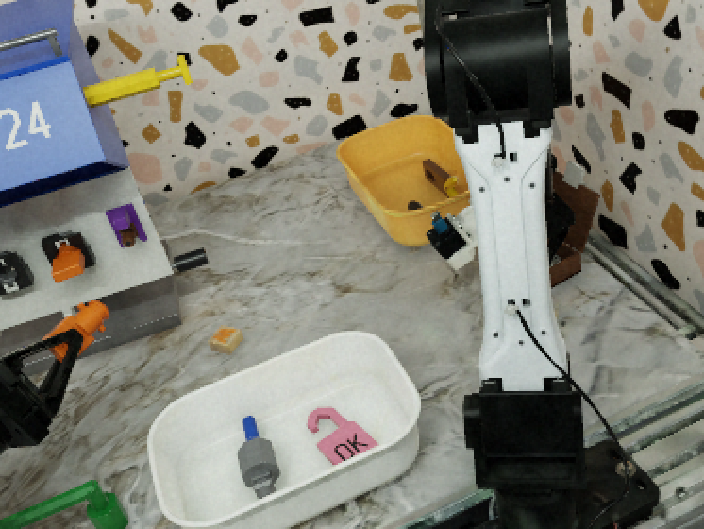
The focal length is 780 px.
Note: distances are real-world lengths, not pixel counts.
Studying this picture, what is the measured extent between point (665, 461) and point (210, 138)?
2.711 feet

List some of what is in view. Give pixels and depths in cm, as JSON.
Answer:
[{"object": "long green bar", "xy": [106, 522], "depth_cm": 72.4}, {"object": "nozzle", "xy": [251, 465], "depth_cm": 71.9}, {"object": "white bin", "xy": [210, 477], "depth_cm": 76.6}, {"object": "tag", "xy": [353, 441], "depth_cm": 75.0}]

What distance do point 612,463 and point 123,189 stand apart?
565mm

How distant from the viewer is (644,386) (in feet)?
2.434

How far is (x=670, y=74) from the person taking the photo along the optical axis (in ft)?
2.568

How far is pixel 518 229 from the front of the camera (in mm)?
514

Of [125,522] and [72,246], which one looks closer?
[125,522]

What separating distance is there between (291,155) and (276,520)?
72.8 cm

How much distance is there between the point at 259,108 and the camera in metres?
1.225

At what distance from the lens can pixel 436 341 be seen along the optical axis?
0.852m

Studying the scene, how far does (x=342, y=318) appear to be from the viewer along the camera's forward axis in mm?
915

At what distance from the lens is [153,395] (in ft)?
2.880

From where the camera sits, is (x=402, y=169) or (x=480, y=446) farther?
(x=402, y=169)

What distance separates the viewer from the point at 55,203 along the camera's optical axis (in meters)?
0.838

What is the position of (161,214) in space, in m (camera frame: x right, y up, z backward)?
(-0.289, 0.076, -1.195)

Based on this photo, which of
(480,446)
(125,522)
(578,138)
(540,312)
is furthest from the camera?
(578,138)

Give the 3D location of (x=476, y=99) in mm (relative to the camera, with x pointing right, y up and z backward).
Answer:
(80, 106, -494)

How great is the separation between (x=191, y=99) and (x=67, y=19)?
39.7 cm
